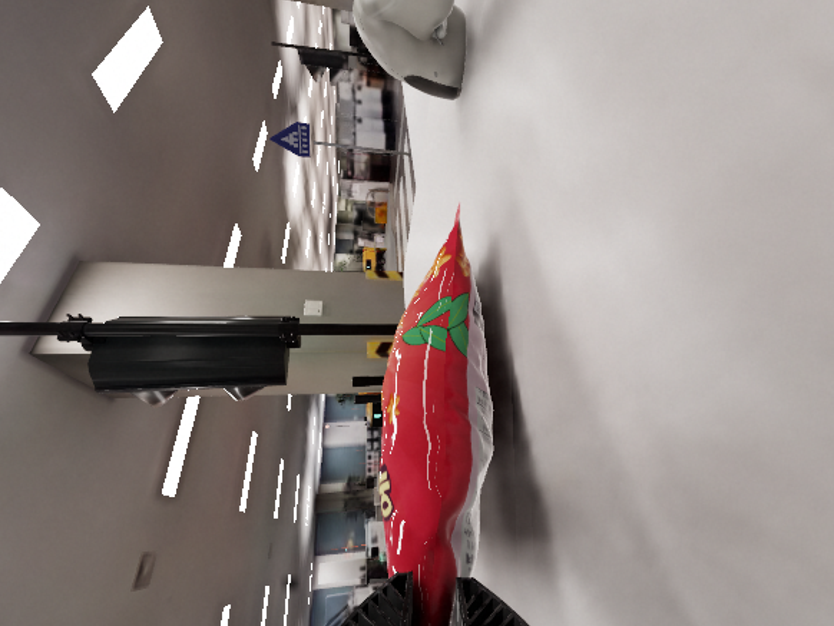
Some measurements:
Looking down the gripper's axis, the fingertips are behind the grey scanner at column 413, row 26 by 153 mm.
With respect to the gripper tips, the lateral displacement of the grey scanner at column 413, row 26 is 14 mm left.
